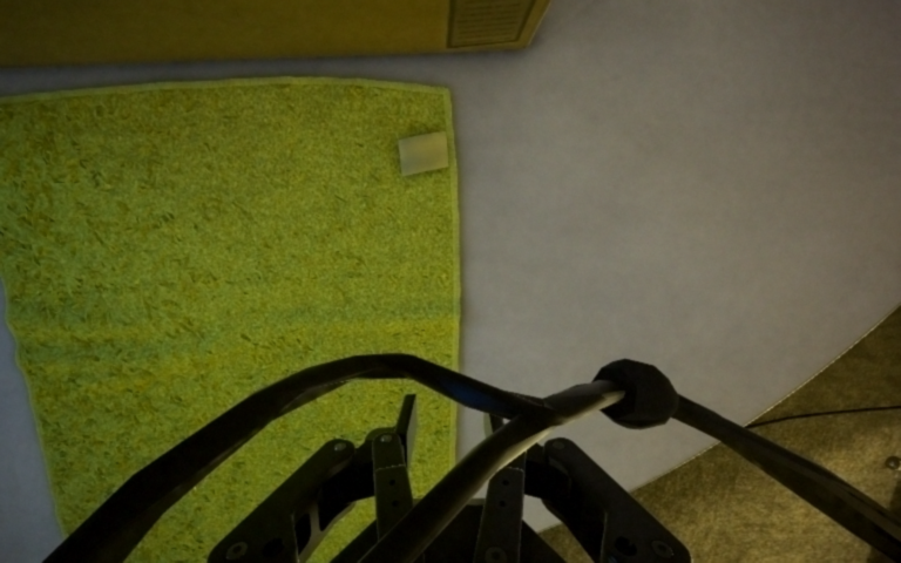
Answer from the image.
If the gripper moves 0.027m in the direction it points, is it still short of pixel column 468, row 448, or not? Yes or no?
Yes
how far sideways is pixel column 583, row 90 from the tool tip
8.3cm to the right
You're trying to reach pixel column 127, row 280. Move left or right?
Left
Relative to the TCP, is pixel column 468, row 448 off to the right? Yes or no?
Yes
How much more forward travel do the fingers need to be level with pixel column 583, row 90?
6.1cm
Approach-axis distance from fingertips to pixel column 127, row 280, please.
5.9cm
